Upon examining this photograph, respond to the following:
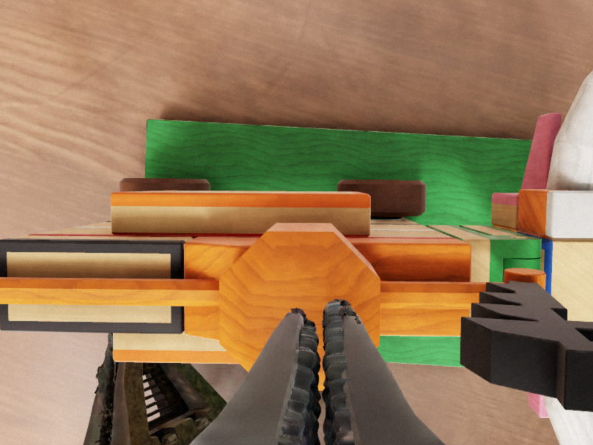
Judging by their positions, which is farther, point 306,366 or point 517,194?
point 517,194

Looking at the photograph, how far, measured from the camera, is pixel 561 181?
0.583 ft

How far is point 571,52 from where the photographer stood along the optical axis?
0.32m

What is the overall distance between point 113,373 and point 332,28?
9.85 inches

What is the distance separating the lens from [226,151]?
31.3cm

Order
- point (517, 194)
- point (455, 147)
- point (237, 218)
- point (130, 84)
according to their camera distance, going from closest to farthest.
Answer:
point (237, 218) < point (517, 194) < point (455, 147) < point (130, 84)

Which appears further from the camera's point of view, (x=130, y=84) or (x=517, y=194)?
(x=130, y=84)

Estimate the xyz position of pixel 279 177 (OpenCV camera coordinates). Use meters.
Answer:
(-0.011, -0.029, 0.312)

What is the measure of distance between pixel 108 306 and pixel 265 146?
171 millimetres

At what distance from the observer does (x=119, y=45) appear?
33.4 cm

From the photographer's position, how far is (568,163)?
0.17m

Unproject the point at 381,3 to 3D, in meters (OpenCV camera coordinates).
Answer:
(0.057, -0.148, 0.322)

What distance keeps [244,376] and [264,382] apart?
294 millimetres

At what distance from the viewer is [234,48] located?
1.082 ft

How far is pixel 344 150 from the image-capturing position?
0.31m

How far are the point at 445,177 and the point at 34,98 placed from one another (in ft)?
0.94

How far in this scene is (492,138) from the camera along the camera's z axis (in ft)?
0.99

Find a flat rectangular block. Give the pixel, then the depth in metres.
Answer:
[134, 218], 0.179 metres
